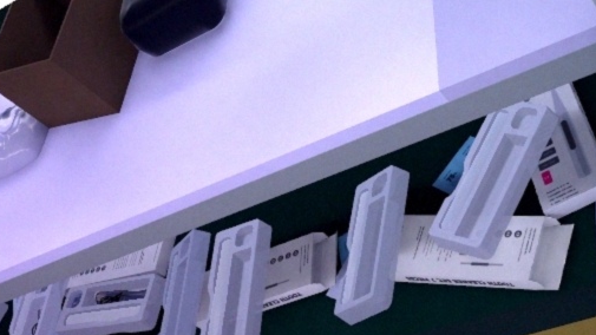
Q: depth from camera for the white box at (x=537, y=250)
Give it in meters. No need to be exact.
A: 1.3 m
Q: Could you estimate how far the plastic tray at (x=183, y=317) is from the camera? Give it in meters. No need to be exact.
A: 1.6 m
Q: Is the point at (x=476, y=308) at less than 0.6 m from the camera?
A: no
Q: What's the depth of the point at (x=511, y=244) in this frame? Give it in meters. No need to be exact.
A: 1.3 m
